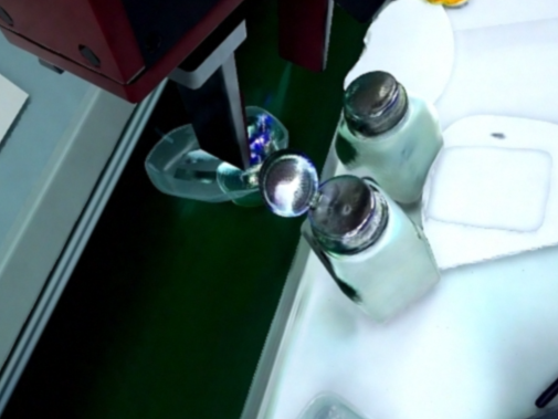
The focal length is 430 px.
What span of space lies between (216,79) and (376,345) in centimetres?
23.7

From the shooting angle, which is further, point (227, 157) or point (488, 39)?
point (488, 39)

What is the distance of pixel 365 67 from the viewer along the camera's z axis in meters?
0.429

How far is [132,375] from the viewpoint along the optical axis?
39.6 cm

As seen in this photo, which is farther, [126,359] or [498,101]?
[126,359]

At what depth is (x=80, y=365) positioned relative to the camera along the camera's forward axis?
16.85 inches

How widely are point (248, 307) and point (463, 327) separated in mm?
175

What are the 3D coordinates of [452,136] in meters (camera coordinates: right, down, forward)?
(0.140, -0.059, 0.348)

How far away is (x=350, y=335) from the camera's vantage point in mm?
321

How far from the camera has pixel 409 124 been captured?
11.59 inches

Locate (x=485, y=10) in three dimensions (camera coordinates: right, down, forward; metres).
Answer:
(0.191, -0.183, 0.400)

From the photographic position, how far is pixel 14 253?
16.7 centimetres

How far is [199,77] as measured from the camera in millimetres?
116

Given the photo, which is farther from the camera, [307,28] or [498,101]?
[498,101]

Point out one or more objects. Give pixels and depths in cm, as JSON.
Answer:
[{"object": "black stick", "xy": [546, 395], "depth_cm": 25.0}, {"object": "square container", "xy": [370, 241], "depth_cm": 22.5}, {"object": "white flat slab", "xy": [504, 186], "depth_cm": 31.0}, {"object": "square bottle", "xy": [396, 157], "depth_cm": 29.8}]

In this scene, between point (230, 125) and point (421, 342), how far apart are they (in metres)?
0.218

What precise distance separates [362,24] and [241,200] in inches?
9.30

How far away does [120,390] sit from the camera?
1.291ft
